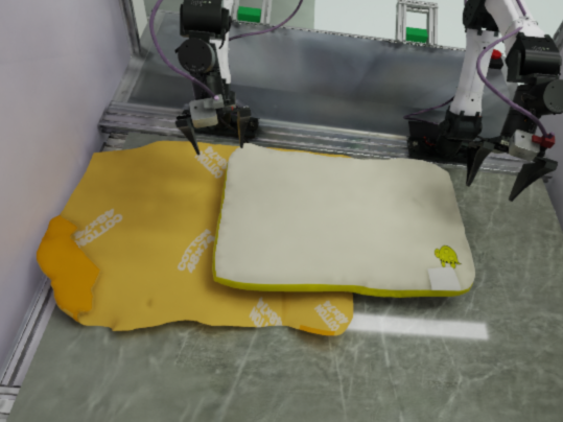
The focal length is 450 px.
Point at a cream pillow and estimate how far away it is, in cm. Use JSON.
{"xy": [281, 244], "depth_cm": 89.0}
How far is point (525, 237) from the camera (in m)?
1.09
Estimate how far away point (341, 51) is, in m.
1.46
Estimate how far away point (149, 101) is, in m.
1.22
